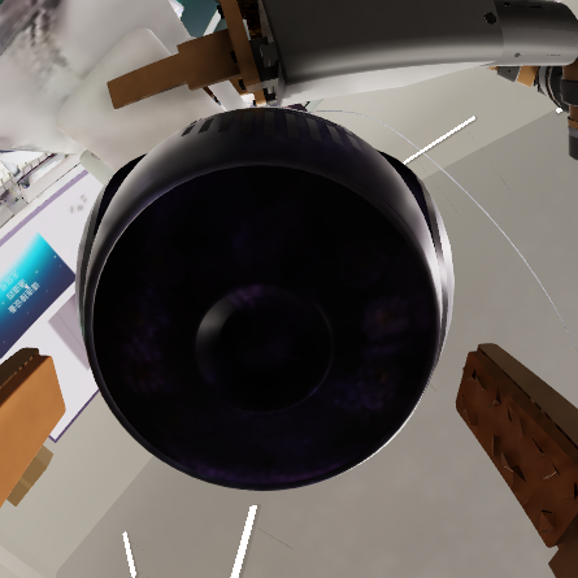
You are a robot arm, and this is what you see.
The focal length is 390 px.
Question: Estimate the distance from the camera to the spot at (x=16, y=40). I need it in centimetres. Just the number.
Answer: 9.0

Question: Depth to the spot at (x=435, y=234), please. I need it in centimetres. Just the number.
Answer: 8.0

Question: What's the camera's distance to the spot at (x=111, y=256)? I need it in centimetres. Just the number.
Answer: 6.4

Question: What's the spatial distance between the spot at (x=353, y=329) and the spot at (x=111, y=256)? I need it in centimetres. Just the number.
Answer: 4.6

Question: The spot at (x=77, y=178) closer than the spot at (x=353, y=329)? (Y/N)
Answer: N.

